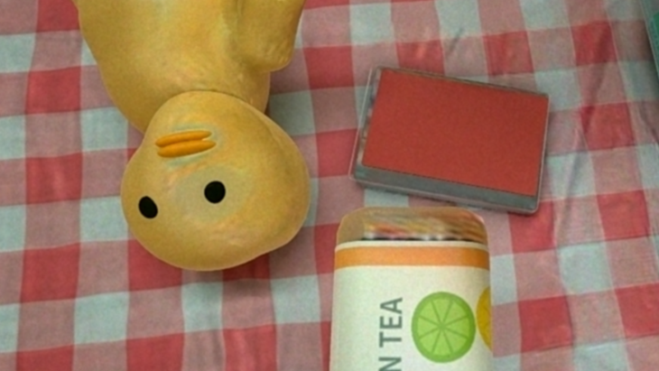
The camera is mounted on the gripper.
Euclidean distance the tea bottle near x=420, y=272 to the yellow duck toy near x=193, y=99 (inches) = 5.9
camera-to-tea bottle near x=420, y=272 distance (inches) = 7.3
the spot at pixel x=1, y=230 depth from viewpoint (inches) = 15.2
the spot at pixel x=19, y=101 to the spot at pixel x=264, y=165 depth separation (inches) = 5.5
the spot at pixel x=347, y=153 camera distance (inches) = 14.4
